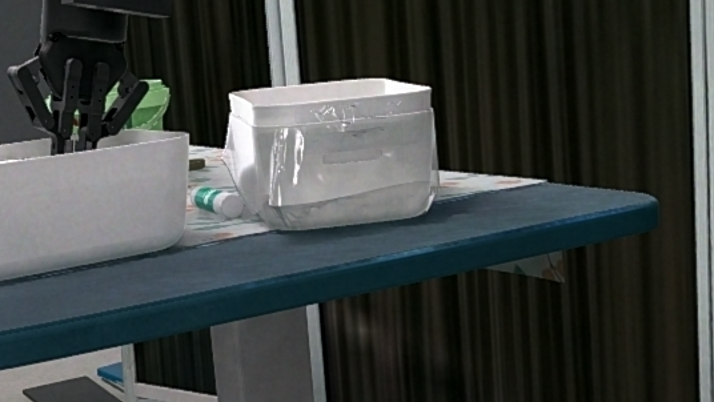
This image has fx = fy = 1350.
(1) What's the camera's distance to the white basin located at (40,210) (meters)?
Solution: 1.09 m
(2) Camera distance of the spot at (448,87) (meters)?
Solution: 2.02 m
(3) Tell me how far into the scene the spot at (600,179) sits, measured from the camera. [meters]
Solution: 1.93 m
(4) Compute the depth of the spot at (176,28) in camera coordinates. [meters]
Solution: 2.85 m
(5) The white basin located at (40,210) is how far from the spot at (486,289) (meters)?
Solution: 1.07 m
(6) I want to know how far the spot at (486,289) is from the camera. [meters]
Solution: 2.05 m
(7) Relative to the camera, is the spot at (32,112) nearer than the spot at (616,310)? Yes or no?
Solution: Yes
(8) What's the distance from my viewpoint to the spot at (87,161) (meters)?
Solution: 1.11 m
